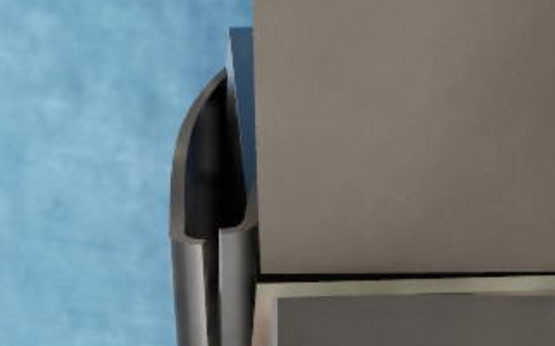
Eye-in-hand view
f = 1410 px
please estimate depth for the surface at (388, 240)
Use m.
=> about 0.130 metres
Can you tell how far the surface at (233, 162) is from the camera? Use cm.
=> about 17.8 centimetres
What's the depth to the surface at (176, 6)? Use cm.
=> about 22.0 centimetres
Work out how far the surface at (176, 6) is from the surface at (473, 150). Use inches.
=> about 4.1 inches
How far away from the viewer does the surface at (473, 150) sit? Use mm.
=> about 124 millimetres
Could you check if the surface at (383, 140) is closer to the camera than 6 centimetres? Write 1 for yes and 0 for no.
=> 0
